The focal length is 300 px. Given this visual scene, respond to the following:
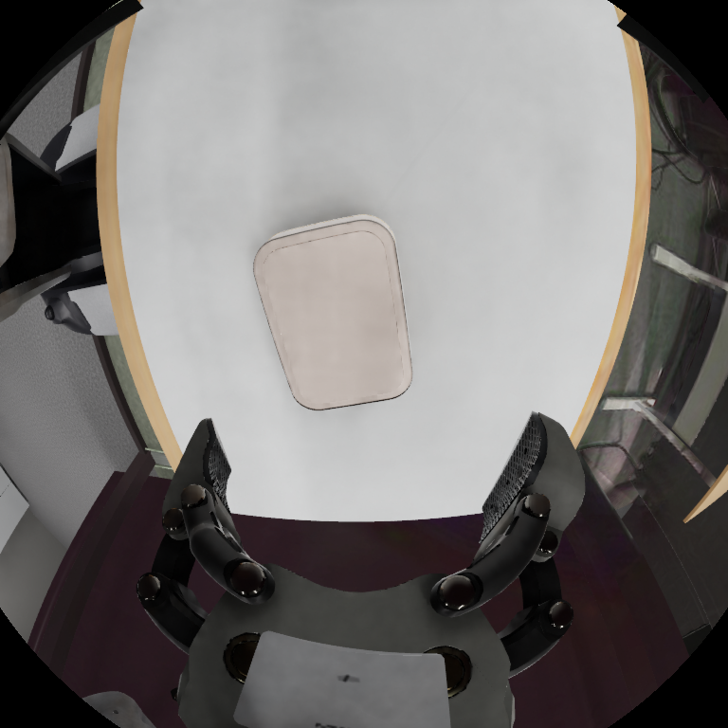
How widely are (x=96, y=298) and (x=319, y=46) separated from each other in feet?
2.300

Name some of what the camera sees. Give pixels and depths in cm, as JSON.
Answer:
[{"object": "soap dish", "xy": [322, 289], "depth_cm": 17.8}]

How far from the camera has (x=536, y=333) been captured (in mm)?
255

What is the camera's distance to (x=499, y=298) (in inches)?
9.41

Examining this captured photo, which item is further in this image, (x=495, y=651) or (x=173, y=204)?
(x=173, y=204)

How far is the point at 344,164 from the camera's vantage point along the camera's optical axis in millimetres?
187

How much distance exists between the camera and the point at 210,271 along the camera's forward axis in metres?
0.221

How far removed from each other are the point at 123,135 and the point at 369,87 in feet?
0.712

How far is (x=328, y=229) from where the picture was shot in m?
0.162

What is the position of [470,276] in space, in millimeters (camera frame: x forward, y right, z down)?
(230, 87, -72)

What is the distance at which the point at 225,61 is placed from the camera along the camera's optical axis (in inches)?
5.24

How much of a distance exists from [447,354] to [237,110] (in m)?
0.273

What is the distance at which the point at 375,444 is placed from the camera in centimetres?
31.2

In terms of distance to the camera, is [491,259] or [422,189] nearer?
[422,189]

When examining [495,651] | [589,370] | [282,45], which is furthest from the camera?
[589,370]

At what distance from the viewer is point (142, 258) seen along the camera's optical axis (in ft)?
0.685

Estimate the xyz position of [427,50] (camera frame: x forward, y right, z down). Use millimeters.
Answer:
(138, 49, -241)

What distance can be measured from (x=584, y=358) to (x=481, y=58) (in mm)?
310
